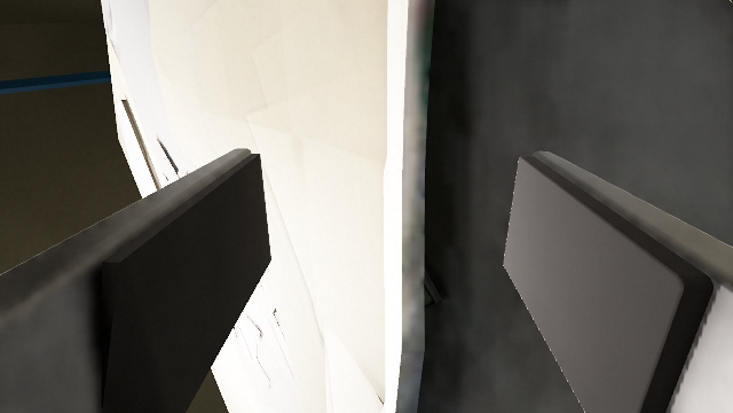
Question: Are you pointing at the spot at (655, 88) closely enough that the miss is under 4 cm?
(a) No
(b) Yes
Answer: a

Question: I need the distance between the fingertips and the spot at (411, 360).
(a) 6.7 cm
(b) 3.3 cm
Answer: a

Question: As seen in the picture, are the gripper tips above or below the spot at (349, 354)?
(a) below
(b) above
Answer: b

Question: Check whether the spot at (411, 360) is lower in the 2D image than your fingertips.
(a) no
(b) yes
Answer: b

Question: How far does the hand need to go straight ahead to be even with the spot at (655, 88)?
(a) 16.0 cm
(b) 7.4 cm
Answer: b

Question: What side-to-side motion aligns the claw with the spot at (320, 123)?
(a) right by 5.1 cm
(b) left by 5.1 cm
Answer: b

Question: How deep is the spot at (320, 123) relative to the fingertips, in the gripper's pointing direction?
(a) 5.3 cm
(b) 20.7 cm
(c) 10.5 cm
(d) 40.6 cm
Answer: b

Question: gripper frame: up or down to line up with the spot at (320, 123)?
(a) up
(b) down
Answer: b

